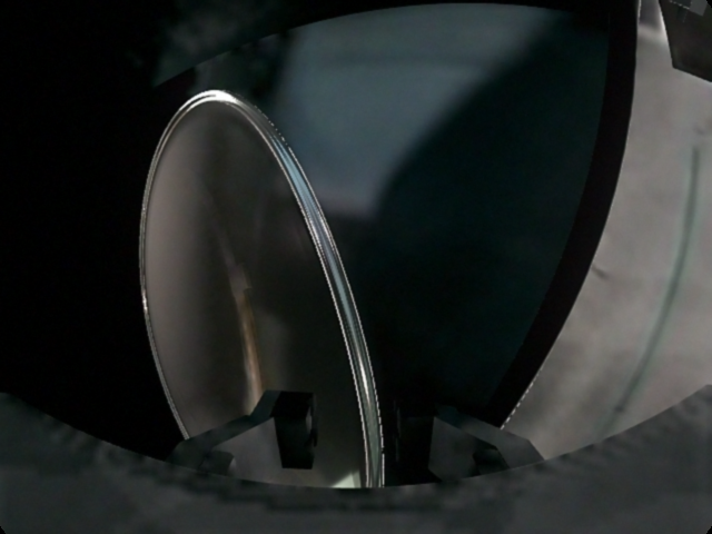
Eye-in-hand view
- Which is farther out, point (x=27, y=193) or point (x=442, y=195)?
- Point (x=27, y=193).
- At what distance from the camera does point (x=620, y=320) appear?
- 8.3 cm.
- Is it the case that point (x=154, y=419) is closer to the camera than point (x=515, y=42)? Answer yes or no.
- No.
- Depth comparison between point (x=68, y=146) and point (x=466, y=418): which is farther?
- Point (x=68, y=146).
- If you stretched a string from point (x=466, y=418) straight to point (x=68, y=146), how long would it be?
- 41.7 cm.
